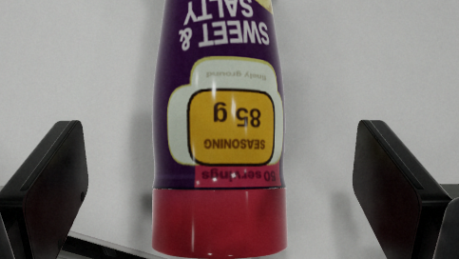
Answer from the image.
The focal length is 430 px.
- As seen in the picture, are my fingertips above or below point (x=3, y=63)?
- below
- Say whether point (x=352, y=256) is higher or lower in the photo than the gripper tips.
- lower
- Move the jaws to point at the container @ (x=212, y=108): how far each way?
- 0.2 centimetres left, 0.3 centimetres up
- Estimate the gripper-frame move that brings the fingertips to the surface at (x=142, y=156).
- 3.3 centimetres left, 3.5 centimetres down, 5.2 centimetres forward
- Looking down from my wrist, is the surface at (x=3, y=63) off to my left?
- yes
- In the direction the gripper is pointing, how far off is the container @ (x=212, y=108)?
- 1.5 centimetres
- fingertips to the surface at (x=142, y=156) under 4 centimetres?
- no
